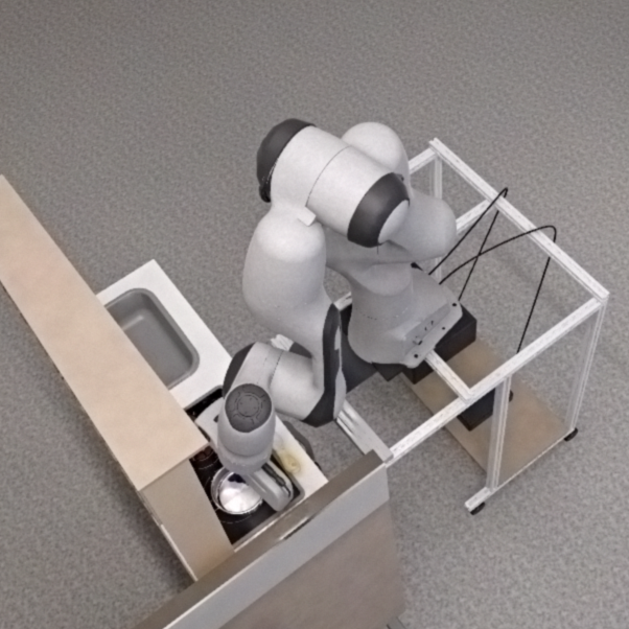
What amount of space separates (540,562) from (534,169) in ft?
3.791

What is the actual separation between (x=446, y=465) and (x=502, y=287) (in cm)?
53.7

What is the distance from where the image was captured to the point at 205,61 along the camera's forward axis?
3.339 metres

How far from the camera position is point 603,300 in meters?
1.963

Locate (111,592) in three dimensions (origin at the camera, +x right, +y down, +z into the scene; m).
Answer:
(-0.479, 0.653, 2.461)

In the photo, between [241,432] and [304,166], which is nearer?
[304,166]

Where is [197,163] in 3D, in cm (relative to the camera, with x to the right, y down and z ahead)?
(-35.9, -46.5, 311.3)

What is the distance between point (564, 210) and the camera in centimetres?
289.0

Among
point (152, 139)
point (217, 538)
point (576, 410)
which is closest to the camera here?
point (217, 538)

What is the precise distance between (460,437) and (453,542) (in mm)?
244

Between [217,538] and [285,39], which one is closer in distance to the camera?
[217,538]

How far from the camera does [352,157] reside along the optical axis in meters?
1.306

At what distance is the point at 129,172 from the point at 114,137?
162 mm

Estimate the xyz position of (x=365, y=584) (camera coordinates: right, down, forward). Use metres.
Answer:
(0.100, 0.531, 2.064)

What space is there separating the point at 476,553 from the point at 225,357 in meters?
0.853

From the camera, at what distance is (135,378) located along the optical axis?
147.0 centimetres

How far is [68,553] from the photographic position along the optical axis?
8.271 ft

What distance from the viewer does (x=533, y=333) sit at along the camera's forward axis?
269.9 cm

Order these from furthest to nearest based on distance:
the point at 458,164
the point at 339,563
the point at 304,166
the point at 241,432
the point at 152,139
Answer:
the point at 152,139
the point at 458,164
the point at 339,563
the point at 241,432
the point at 304,166

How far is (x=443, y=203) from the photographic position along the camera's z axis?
5.345 feet

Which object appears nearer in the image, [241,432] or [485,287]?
[241,432]

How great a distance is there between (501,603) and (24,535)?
115.5 cm

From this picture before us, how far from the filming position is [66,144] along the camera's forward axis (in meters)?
3.207
